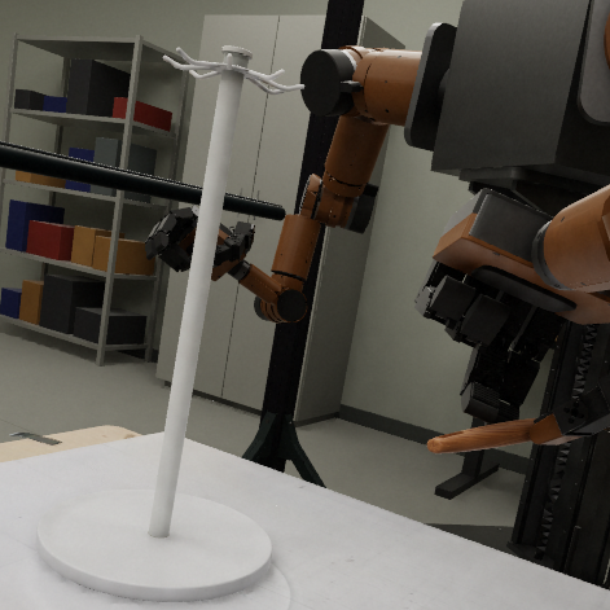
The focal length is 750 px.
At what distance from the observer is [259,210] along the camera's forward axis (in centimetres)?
223.9

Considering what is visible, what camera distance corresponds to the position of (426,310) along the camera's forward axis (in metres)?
0.550

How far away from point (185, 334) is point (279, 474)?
13.45 inches

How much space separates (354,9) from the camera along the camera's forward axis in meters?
2.234

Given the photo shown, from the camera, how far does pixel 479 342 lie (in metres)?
0.550

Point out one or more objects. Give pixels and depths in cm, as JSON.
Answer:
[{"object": "white hanging stand", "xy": [183, 549], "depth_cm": 63.7}, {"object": "whisk", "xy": [514, 434], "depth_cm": 54.8}]

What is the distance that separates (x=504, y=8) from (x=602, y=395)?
0.781 meters

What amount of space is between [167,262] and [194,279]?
3.218 feet

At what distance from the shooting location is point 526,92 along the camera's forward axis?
103.4 centimetres

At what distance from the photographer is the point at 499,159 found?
107.2 centimetres

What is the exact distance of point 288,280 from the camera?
1.717m

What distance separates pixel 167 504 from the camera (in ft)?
2.140

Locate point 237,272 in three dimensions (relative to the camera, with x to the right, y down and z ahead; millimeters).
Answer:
(-143, -64, 1627)

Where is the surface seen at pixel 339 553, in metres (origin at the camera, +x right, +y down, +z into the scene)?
(0.034, 0.241, 0.710)
